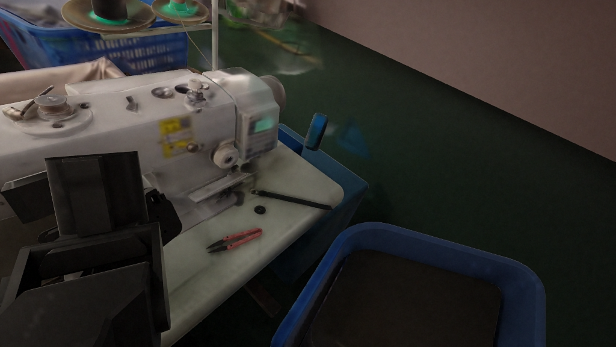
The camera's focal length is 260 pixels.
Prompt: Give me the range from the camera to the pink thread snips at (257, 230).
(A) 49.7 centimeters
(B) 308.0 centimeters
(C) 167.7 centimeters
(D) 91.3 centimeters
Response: A

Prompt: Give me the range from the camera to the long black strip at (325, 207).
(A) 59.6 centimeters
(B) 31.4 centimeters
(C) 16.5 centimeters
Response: A

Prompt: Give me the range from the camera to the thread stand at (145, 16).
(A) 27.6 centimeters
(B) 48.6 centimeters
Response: B

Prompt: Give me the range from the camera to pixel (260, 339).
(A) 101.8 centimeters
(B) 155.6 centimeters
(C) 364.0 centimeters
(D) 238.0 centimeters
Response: A

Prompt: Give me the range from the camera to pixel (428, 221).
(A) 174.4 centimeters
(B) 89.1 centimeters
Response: A

